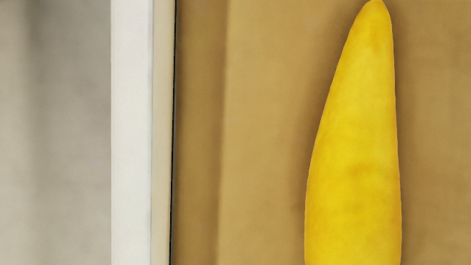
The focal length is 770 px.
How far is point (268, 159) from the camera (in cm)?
30.0
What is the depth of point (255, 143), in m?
0.30
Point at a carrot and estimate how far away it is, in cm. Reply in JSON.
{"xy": [352, 245], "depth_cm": 27.0}
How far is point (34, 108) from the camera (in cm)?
78.9
